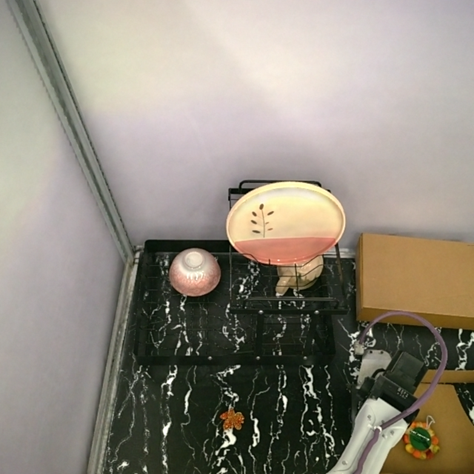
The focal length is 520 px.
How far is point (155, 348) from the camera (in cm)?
113.1
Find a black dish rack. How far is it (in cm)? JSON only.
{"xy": [243, 359], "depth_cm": 104.9}
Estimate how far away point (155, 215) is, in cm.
119.5
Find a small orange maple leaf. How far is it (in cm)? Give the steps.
Pixel: (235, 421)
Endpoints: (231, 408), (232, 427)
Apparent size = √((232 - 231)² + (427 - 408)²) = 19 px
Actual size ≈ 3.6 cm
Depth = focal length · actual size / apparent size = 520 · 3.6 / 19 = 98.5 cm
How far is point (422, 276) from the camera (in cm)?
113.0
